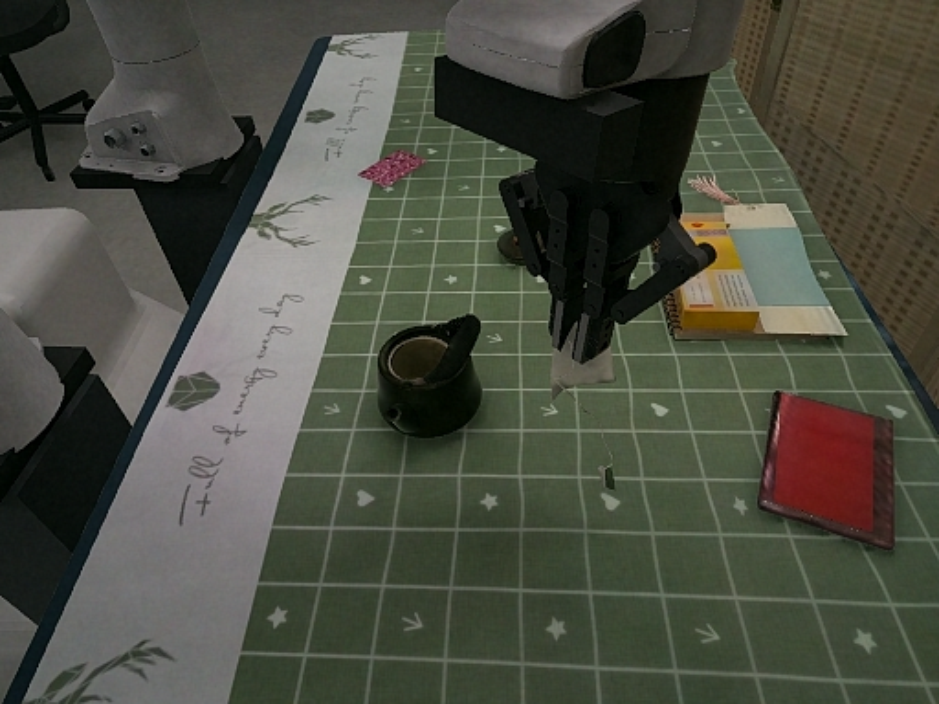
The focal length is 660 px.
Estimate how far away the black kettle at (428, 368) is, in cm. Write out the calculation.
Physical span ~ 10.0 cm
Edges: (427, 324), (430, 437)
Apparent span = sqrt((430 - 427)**2 + (437 - 324)**2) = 113 px
Distance = focal length * physical span / apparent span = 660 * 10.0 / 113 = 58.4 cm
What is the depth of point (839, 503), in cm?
49.2
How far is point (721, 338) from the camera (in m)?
0.633
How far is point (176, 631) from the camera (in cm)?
46.1
